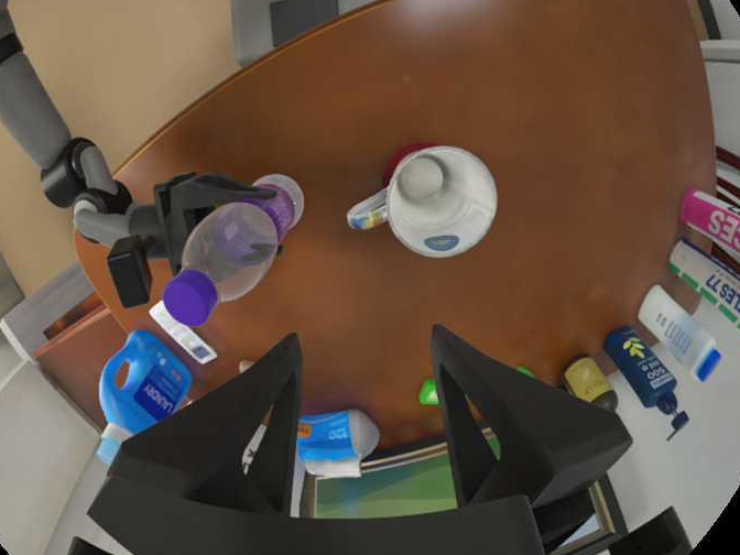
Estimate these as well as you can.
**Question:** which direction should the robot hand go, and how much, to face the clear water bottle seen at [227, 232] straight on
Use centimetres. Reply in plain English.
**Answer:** About 8.3cm to the left and 0.9cm up.

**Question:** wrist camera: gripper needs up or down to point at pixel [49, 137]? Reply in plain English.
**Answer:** Should be up.

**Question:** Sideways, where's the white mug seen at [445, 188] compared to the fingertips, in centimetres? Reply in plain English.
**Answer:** 9.9cm to the right to line up with the white mug.

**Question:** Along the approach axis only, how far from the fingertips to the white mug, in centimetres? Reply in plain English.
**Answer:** Around 24.4cm to go.

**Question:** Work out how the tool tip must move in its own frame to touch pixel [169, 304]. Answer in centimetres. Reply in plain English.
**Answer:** The hand-frame displacement from the fingertips to pixel [169, 304] is 10.7cm to the left, 1.4cm down and 3.8cm forward.

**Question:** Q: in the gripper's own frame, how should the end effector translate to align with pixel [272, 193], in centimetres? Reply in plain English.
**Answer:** Translate 7.2cm to the left and 1.2cm up.

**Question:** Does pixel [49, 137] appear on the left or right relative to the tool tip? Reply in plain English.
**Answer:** Left, no doubt.

